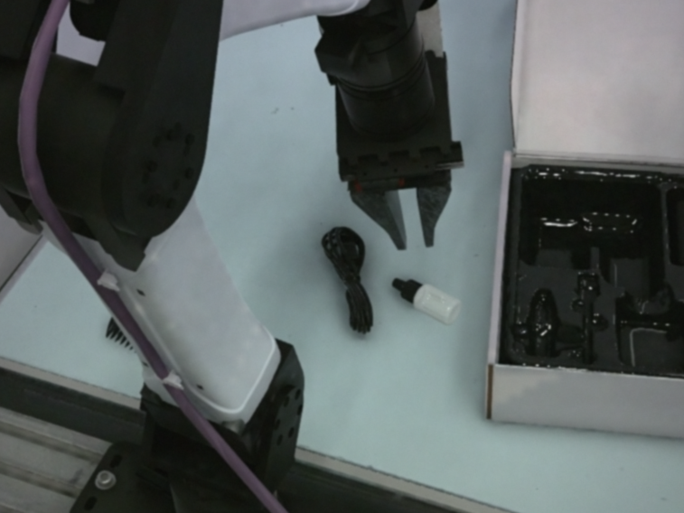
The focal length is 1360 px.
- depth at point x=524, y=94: 106.9 centimeters.
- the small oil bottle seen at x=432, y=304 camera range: 98.8 centimeters.
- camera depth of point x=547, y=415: 91.8 centimeters.
